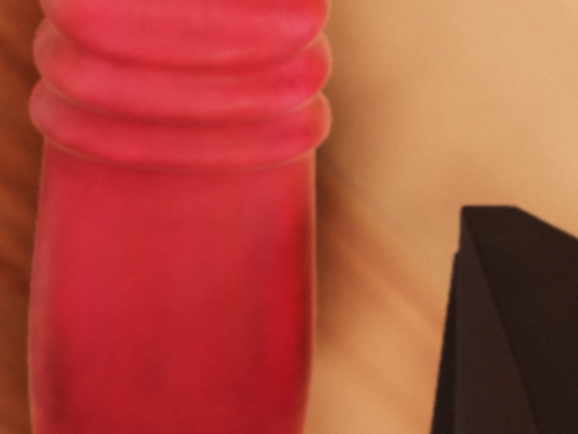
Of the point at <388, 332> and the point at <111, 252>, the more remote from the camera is the point at <388, 332>.
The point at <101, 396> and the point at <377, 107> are 0.03 meters apart.
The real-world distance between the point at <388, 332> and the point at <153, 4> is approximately 0.05 meters.
